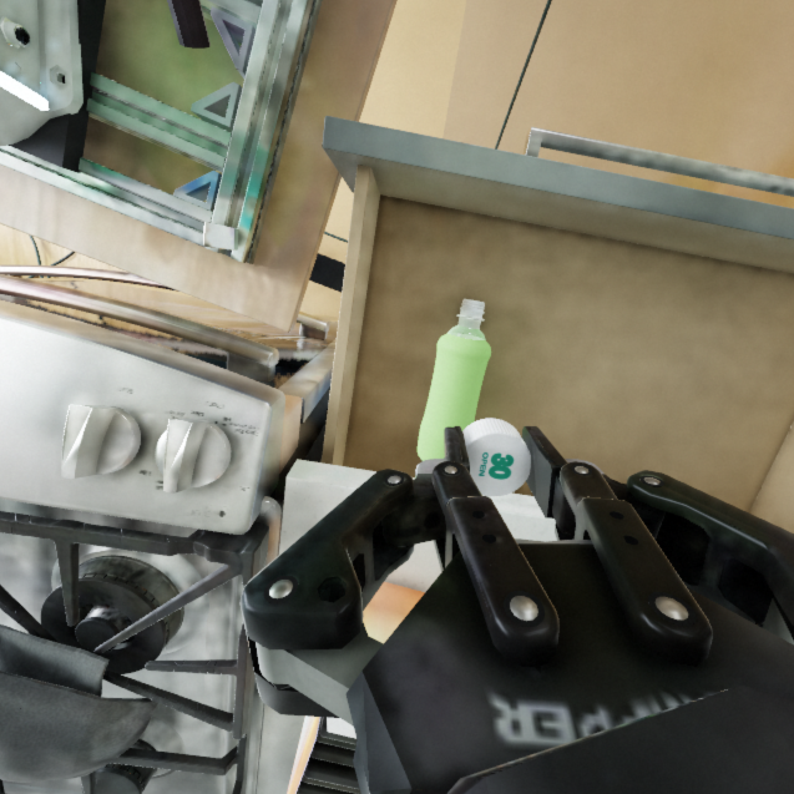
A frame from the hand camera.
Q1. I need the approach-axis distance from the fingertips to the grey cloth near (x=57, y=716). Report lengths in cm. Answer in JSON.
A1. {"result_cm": 6.1}

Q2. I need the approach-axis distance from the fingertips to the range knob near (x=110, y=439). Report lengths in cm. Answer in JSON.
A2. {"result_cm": 10.1}

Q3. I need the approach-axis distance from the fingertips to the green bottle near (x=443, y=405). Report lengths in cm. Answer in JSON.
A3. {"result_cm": 26.2}

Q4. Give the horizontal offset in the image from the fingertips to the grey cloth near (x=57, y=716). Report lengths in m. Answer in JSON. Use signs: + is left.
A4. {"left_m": 0.329}

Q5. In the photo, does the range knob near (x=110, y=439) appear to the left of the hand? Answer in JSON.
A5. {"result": true}

